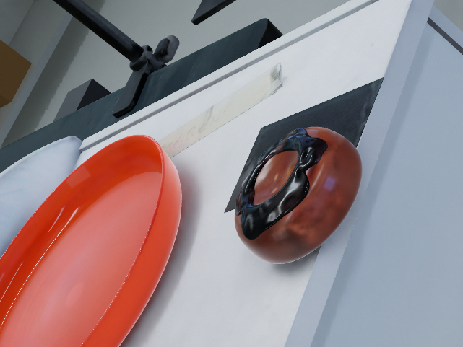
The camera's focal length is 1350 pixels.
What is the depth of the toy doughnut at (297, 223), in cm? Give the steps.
True size ≈ 6.0 cm
Opposite edges: (256, 256), (338, 133)
Size in the image = √((338 - 256)² + (256 - 133)²) = 148 px
Distance from the camera = focal length · true size / size in the image = 1350 · 6.0 / 148 = 54.7 cm
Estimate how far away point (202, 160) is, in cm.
69.7
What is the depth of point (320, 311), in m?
0.546
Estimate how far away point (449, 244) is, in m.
0.622
